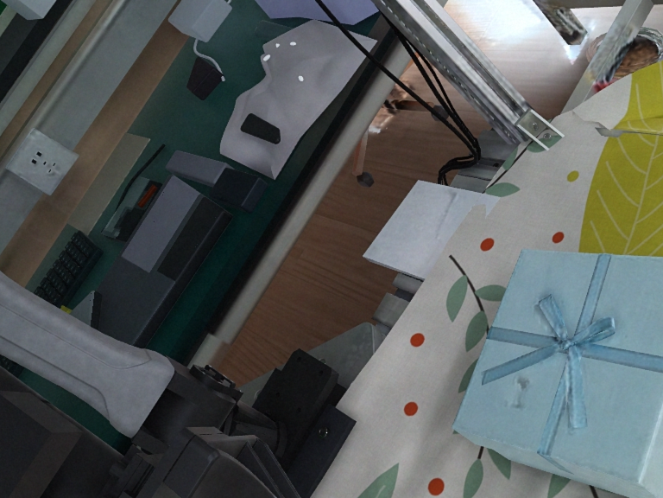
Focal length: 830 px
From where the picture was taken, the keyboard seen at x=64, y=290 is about 135 cm away.
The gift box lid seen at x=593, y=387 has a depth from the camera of 54 cm.
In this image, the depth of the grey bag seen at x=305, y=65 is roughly 113 cm.
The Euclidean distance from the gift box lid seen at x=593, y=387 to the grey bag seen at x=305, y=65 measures 71 cm.
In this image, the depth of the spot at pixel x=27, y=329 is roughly 63 cm.
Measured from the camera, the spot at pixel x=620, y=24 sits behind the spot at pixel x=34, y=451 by 141 cm.
